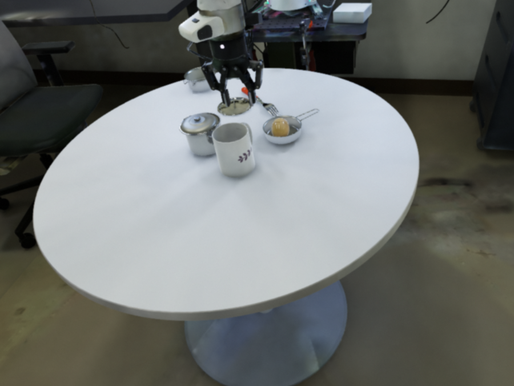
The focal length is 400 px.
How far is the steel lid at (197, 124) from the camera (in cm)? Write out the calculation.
Real span ≈ 9.5 cm
Edge pixels: (179, 128), (218, 120)
Apparent span = √((218 − 179)² + (128 − 120)²) = 40 px
Distance from the camera = focal length × real span ÷ apparent span = 400 × 9.5 ÷ 40 = 95.0 cm
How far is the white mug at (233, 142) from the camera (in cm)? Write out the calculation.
Real span ≈ 12.5 cm
Edge pixels: (228, 123), (242, 176)
Apparent span = √((242 − 228)² + (176 − 123)²) = 55 px
Distance from the camera = focal length × real span ÷ apparent span = 400 × 12.5 ÷ 55 = 90.9 cm
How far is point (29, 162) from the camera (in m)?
2.34
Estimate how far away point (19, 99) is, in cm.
181.4
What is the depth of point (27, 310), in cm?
157.2
